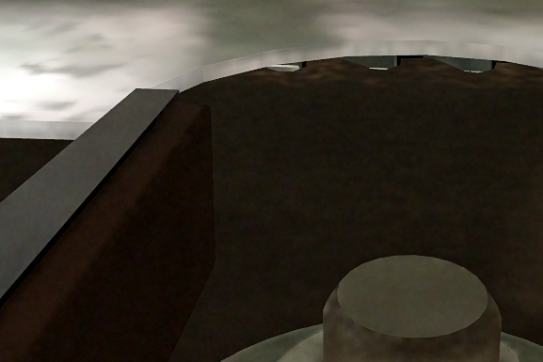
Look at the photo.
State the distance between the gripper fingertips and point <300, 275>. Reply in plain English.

That's about 4.9 centimetres.

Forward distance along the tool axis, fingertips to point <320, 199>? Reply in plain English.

Point <320, 199> is 5.8 centimetres ahead.

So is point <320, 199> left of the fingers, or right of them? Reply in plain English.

Left, that's it.

